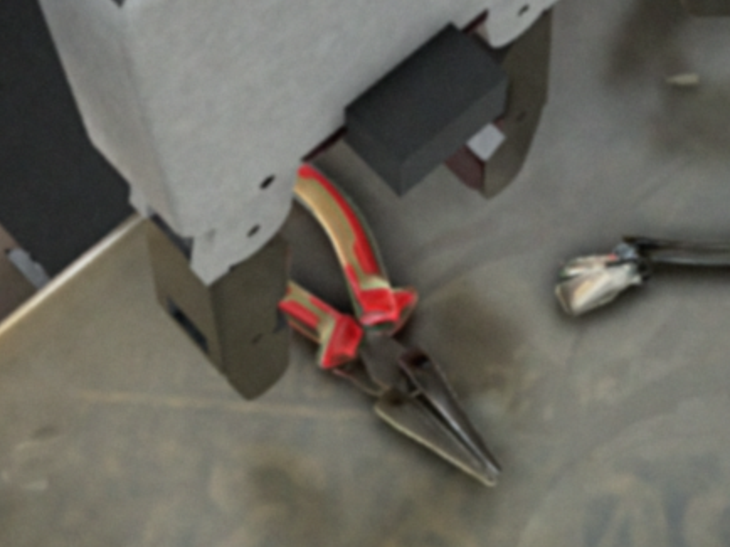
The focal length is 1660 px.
Guess how far the point at (589, 527) is from the lens. [inches]
25.4 in
How much distance separates the camera from the point at (308, 78) in inches?
16.4 in
Relative to the camera, is the point at (338, 207) nearer than the point at (386, 170)?
no
which one is more distant the point at (238, 111) or the point at (86, 229)
the point at (86, 229)
Does the point at (142, 295) fall at a range of less than 50 in from the camera?
yes
